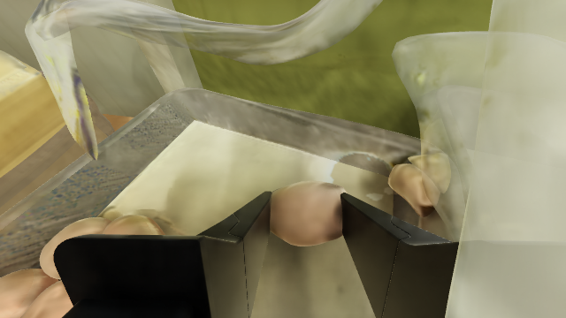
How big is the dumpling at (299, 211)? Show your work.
Real span ≈ 3.6 cm
Edges: (270, 209), (342, 216)
Span in pixels = √((342 − 270)² + (216 − 209)²) = 72 px
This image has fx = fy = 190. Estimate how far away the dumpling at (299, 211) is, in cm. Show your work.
Depth = focal length × real span ÷ span in pixels = 190 × 3.6 ÷ 72 = 9.5 cm
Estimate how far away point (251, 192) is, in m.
0.15
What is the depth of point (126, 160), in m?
0.15
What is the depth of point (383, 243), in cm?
6.2
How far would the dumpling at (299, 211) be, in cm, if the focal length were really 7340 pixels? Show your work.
Depth = focal length × real span ÷ span in pixels = 7340 × 3.6 ÷ 72 = 367.0 cm
